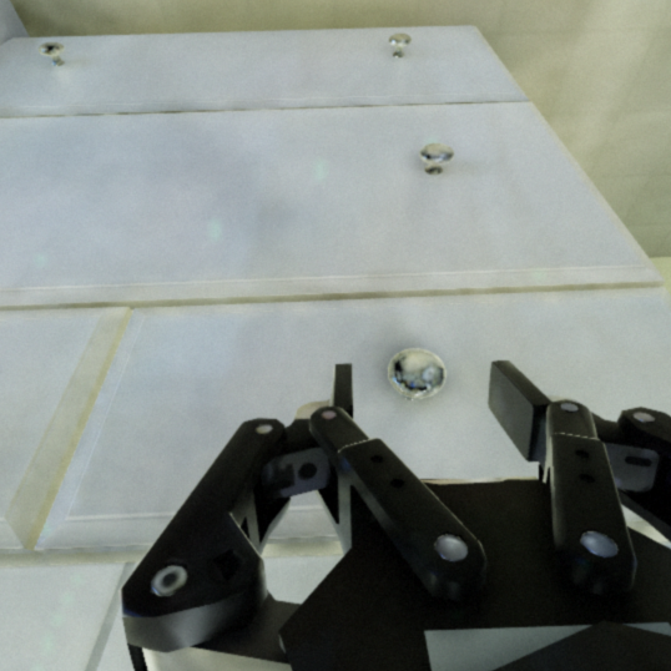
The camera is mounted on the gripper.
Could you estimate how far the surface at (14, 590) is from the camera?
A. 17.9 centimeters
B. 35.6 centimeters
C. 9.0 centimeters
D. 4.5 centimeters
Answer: A.
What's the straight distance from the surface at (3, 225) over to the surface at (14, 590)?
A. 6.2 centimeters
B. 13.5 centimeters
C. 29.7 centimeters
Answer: C.
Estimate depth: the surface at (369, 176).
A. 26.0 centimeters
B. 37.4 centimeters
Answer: B.
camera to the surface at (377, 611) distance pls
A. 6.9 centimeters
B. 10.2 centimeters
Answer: A.
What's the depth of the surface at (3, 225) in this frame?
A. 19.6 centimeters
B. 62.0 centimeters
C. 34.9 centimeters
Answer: C.
